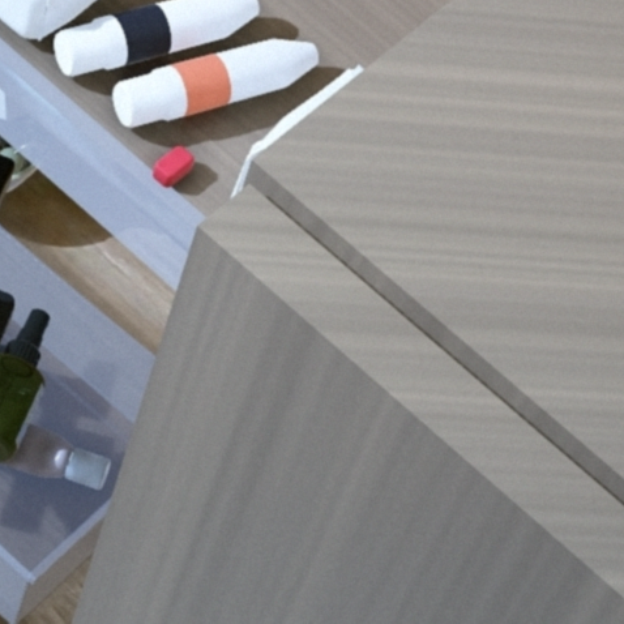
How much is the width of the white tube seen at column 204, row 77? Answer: Best guess: 0.1 ft.
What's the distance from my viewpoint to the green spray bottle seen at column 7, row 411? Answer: 5.7 ft or so.
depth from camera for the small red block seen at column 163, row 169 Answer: Close to 4.8 ft.
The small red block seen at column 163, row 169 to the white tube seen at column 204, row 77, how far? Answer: The distance is about 0.2 ft.
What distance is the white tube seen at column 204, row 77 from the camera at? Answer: Around 4.8 ft.
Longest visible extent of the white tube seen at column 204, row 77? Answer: I'd say 0.4 ft.
